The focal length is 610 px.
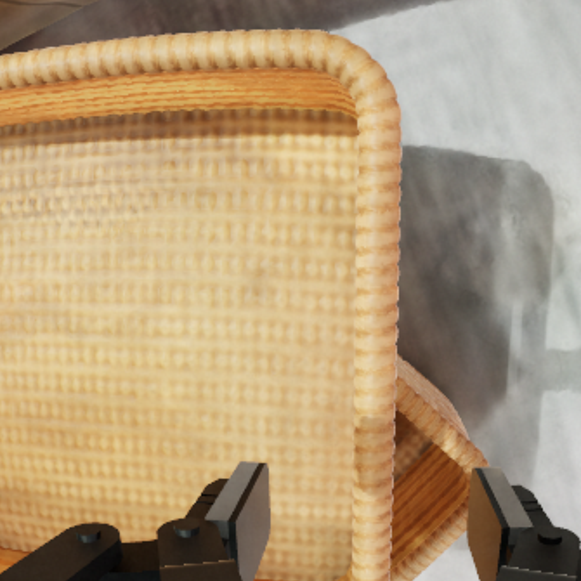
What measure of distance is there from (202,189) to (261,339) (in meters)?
0.086

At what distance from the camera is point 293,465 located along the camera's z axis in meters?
0.331

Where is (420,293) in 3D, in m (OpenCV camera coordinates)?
(0.096, 0.002, 0.442)

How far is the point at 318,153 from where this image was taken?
1.023ft

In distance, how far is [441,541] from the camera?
33.0 centimetres

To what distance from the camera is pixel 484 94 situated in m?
0.421

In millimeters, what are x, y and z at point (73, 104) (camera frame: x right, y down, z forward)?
(-114, -96, 295)

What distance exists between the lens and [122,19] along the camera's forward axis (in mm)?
453

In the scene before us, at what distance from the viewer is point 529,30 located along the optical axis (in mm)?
411

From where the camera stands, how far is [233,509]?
121 mm

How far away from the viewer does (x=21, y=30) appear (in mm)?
397

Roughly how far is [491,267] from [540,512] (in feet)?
1.089

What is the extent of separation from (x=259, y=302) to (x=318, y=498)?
0.115 m

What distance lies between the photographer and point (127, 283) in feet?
1.092

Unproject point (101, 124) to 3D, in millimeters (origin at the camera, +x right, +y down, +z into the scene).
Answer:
(-108, -94, 326)

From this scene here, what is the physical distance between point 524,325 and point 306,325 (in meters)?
0.200
